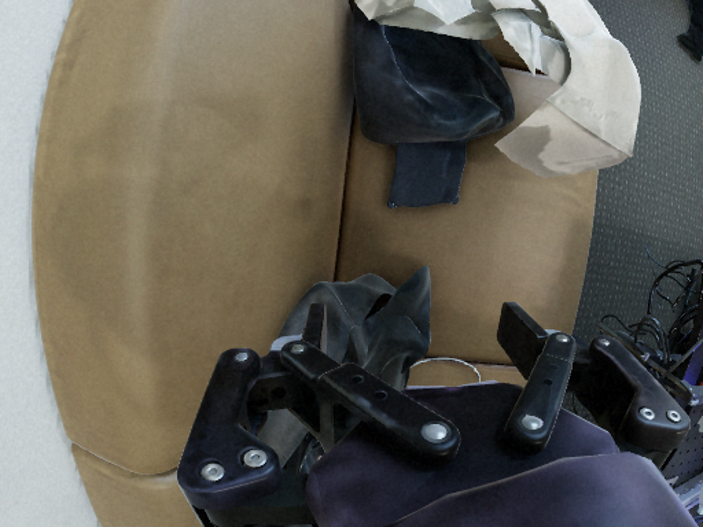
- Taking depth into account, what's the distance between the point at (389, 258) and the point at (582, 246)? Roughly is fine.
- Estimated: 39 centimeters.
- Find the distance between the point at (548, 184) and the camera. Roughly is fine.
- About 55 centimeters.
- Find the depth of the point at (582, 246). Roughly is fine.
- Estimated at 57 centimeters.
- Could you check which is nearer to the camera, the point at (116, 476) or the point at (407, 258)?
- Going with the point at (116, 476).
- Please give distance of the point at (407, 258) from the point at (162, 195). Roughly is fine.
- It comes to 45 centimeters.
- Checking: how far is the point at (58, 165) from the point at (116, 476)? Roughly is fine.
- 30 centimeters or so.
